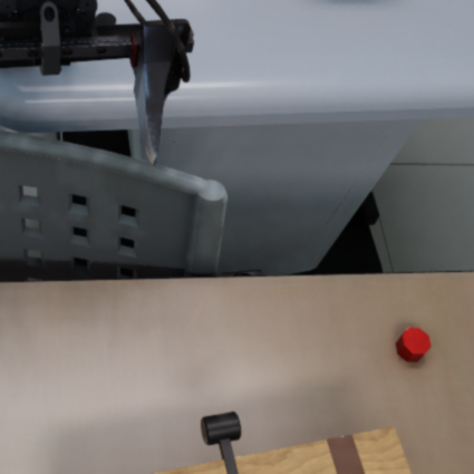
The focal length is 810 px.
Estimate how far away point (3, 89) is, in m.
0.673
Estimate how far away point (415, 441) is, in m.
0.542
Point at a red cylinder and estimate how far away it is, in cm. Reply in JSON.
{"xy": [409, 348], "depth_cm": 56.4}
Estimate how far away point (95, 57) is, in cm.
49.4
